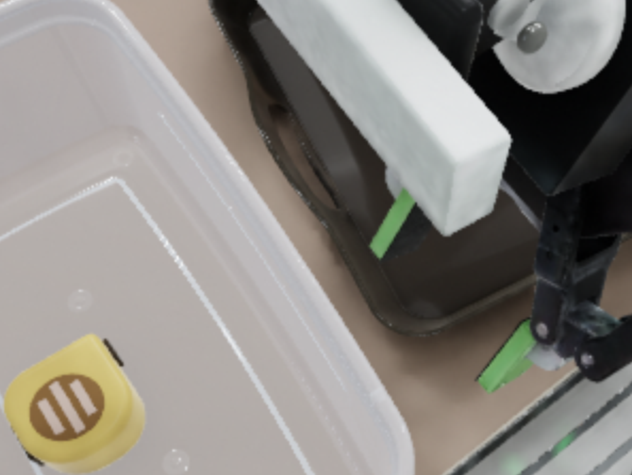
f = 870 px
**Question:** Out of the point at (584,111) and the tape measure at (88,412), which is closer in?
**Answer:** The nearer one is the point at (584,111).

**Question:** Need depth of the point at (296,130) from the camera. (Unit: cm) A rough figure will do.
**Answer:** 55 centimetres from the camera.

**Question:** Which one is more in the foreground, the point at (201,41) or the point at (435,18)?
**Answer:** The point at (435,18) is the nearer one.

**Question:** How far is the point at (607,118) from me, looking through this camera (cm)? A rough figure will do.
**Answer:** The point at (607,118) sits about 20 centimetres away.

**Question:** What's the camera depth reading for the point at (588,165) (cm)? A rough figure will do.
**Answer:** About 21 centimetres.

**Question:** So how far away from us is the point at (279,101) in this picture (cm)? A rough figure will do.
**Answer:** The camera is 56 centimetres from the point at (279,101).

